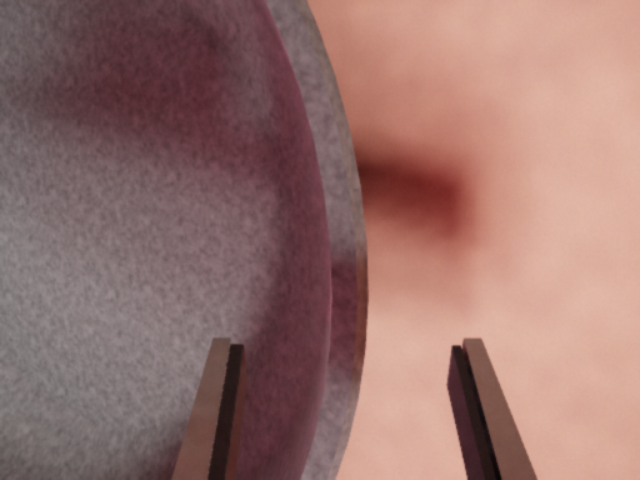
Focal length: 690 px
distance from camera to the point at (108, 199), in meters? Around 0.286 m.
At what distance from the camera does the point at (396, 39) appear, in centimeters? Around 21.6 cm.
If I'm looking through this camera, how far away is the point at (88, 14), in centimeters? Around 27.2 cm.
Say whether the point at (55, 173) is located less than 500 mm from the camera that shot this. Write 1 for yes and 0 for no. 1
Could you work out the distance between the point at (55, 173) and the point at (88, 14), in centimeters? Around 6.9 cm.
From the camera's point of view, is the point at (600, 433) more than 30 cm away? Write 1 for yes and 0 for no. 0
